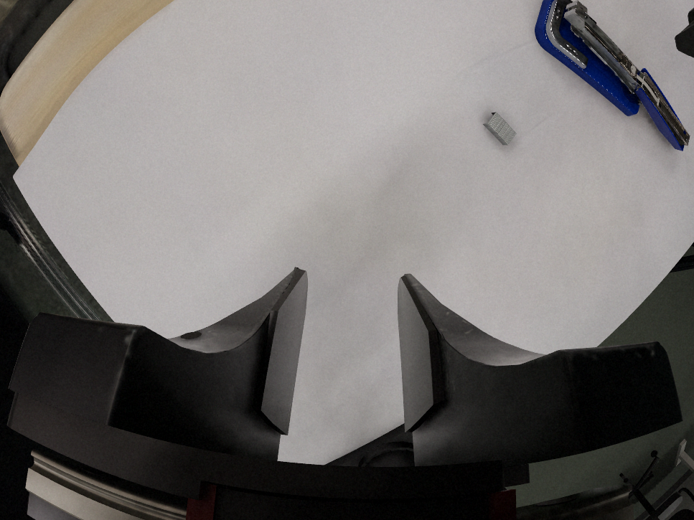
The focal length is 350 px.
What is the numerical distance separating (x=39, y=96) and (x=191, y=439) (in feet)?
1.155

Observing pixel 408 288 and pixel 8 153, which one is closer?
pixel 408 288

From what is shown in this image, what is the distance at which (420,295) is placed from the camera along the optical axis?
115 millimetres

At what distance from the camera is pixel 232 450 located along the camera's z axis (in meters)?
0.064

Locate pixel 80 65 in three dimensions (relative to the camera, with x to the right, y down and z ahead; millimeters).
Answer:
(-230, -169, 203)

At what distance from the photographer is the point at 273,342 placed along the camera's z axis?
88 mm

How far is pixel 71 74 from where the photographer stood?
204mm

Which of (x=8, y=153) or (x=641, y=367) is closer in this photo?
(x=641, y=367)

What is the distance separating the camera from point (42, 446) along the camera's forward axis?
2.250ft

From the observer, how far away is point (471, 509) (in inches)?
0.98

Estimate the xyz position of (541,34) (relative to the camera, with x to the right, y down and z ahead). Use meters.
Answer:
(0.158, -0.181, 0.208)

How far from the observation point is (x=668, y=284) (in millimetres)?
1126

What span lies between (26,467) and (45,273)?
0.632 m

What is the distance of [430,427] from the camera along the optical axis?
91 millimetres

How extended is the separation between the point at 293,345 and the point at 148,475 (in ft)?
0.322

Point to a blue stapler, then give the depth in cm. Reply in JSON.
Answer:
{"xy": [606, 76], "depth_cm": 21.7}

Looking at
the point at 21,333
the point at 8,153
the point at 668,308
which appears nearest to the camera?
the point at 8,153

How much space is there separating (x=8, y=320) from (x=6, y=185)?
18.86 inches
